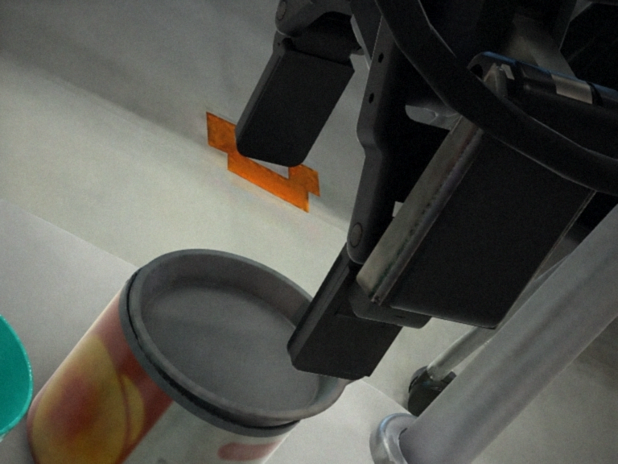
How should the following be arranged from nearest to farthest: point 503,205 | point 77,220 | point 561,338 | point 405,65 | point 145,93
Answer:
point 503,205, point 405,65, point 561,338, point 77,220, point 145,93

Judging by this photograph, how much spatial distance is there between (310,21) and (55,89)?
1.098m

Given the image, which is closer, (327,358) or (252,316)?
(327,358)

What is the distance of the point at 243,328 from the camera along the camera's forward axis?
1.315 ft

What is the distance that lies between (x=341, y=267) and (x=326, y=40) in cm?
8.3

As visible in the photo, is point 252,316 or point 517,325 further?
point 517,325

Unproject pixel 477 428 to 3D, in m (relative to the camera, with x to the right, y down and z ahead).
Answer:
(0.058, 0.068, 0.476)

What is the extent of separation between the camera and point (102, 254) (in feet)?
1.588

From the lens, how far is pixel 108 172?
1373 mm

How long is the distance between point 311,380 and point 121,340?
58mm

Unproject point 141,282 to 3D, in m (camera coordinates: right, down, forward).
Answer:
(-0.046, 0.014, 0.384)

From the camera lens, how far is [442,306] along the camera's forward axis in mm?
287

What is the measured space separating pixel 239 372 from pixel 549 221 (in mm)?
133

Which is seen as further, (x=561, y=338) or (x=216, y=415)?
(x=561, y=338)

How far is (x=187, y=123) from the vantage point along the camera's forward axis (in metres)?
1.538

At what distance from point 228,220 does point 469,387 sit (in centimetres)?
98.0

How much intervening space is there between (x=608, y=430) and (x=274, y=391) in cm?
128.8

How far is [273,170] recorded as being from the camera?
1578 mm

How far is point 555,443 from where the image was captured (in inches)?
59.64

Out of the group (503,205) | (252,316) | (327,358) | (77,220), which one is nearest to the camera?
(503,205)

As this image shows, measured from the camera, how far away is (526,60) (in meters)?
0.273

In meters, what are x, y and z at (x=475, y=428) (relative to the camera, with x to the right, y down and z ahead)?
(0.057, 0.068, 0.477)

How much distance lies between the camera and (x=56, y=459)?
386mm
